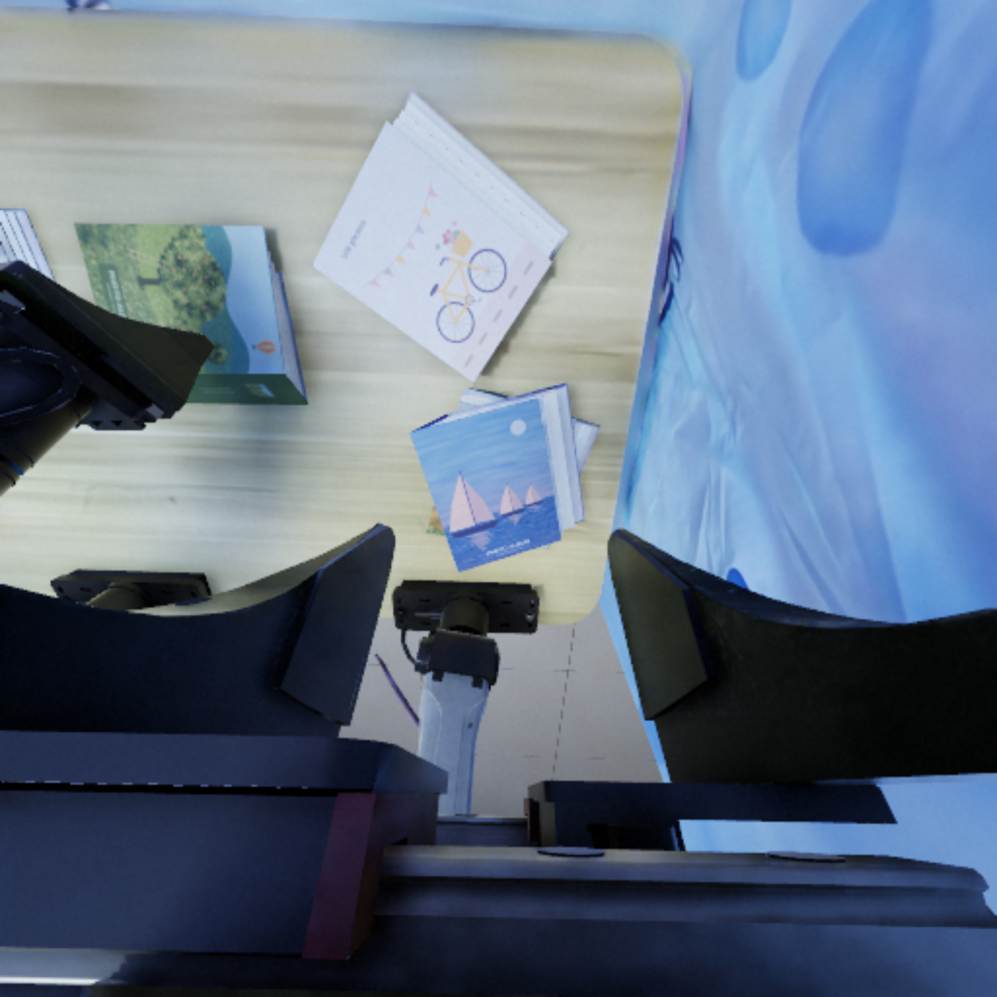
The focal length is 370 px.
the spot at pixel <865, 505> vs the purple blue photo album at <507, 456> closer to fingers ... the spot at pixel <865, 505>
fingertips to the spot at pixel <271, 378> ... 365 mm
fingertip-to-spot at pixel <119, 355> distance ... 280 mm
